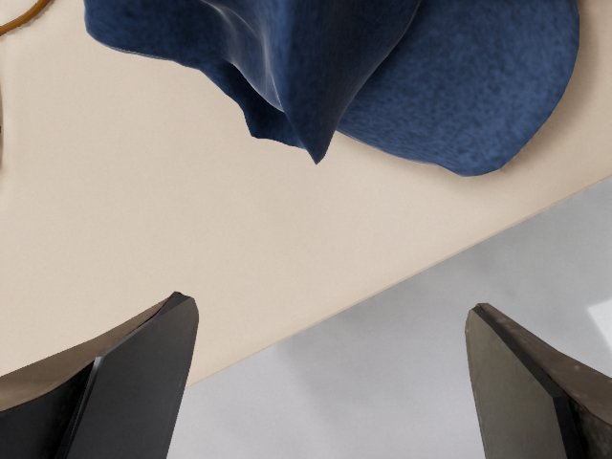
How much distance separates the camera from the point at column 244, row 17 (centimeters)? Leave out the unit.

19

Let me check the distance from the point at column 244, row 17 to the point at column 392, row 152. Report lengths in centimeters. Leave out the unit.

11

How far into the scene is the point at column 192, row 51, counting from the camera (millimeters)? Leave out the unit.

228

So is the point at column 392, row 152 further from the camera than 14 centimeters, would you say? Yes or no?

yes

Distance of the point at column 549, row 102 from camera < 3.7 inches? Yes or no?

no

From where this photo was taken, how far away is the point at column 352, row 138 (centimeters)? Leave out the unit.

29

